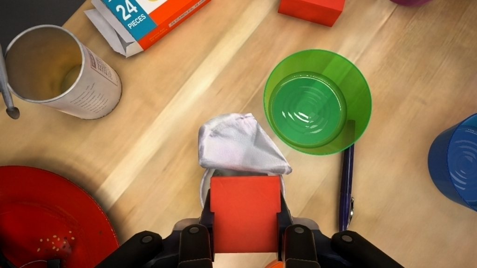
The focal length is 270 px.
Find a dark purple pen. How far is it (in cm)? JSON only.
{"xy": [347, 151], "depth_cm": 32.3}
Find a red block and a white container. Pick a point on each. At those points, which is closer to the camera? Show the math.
Red block: pixel (245, 197), depth ≈ 13.3 cm
White container: pixel (65, 84), depth ≈ 33.3 cm
Comparison: 13.3 < 33.3
Closer: red block
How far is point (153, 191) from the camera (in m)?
0.321
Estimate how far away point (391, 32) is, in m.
0.356
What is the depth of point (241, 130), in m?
0.229
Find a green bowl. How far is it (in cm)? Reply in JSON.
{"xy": [296, 104], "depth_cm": 33.5}
